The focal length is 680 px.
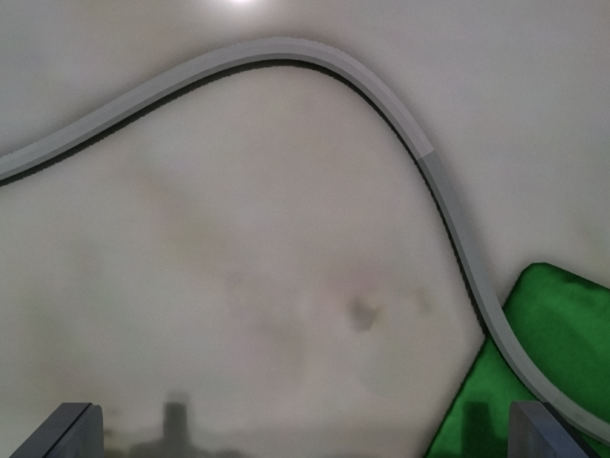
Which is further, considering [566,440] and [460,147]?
[460,147]

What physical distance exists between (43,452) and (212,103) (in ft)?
0.397

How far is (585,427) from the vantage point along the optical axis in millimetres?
202

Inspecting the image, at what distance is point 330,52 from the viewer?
0.200 m

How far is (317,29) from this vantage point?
207 mm

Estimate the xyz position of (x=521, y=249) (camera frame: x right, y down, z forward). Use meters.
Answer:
(0.068, 0.006, 0.214)

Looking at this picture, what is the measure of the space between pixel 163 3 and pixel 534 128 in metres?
0.119

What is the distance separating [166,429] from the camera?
0.219 metres

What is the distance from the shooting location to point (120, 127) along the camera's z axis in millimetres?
209

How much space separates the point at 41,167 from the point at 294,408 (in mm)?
109

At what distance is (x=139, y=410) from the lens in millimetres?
219

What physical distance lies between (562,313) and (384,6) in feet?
0.352

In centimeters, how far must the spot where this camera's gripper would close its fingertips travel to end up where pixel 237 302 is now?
6.6

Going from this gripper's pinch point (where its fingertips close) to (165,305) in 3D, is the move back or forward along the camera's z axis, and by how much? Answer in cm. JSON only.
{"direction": "forward", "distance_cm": 5.9}

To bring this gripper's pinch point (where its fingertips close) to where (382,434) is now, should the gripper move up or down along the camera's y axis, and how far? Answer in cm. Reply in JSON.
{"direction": "down", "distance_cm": 2.2}

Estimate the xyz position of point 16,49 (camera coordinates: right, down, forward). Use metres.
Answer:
(-0.087, -0.054, 0.206)

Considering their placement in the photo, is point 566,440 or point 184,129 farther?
point 184,129

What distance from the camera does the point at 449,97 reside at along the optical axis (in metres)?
0.209

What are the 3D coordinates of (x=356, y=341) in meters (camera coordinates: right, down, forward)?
(0.016, 0.036, 0.217)

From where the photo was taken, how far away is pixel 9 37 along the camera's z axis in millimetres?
206

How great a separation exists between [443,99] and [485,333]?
0.075m

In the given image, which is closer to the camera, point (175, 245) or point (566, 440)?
point (566, 440)

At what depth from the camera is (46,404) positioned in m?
0.218

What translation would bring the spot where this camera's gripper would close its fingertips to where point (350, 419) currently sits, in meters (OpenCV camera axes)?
(0.014, 0.017, 0.063)

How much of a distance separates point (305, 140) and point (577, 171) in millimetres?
85
